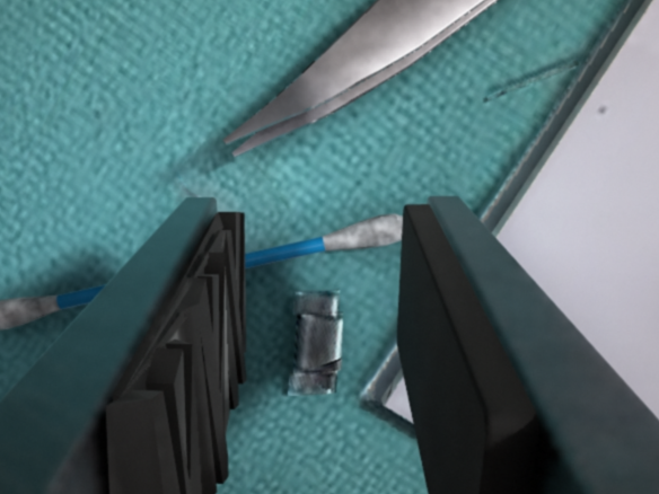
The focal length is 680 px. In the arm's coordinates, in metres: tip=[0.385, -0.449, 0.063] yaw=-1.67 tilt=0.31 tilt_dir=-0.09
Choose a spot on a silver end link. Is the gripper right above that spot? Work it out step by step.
Silver end link: at (316, 305)
Where the gripper would land: (322, 264)
Offset right in the image ≈ -0.001 m
Offset up in the image ≈ -0.007 m
Image right, in the arm's axes = (cos(yaw), sin(yaw)) = (cos(-1.67), sin(-1.67)) = (-0.099, -0.995)
Image up, in the arm's axes = (-sin(yaw), cos(yaw)) = (0.995, -0.099)
Move = offset right * image right + offset up * image up = -0.001 * (-0.099, -0.995) + (-0.007) * (0.995, -0.099) = (-0.007, 0.002) m
New position = tip + move = (0.385, -0.449) + (-0.007, 0.002) = (0.378, -0.447) m
Length of the move = sqrt((-0.007)^2 + 0.002^2) = 0.007 m
Lined up (within 0.02 m)? 0.007 < 0.02, so yes
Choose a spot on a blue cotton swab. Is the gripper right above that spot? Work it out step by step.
Blue cotton swab: at (387, 227)
Where the gripper would land: (322, 264)
Offset right in the image ≈ 0.010 m
Offset up in the image ≈ 0.006 m
Image right, in the arm's axes = (cos(yaw), sin(yaw)) = (cos(-1.67), sin(-1.67)) = (-0.099, -0.995)
Image up, in the arm's axes = (-sin(yaw), cos(yaw)) = (0.995, -0.099)
Move = offset right * image right + offset up * image up = 0.010 * (-0.099, -0.995) + 0.006 * (0.995, -0.099) = (0.005, -0.011) m
New position = tip + move = (0.385, -0.449) + (0.005, -0.011) = (0.390, -0.460) m
Length of the move = sqrt(0.005^2 + (-0.011)^2) = 0.012 m
Lined up (within 0.02 m)? 0.012 < 0.02, so yes
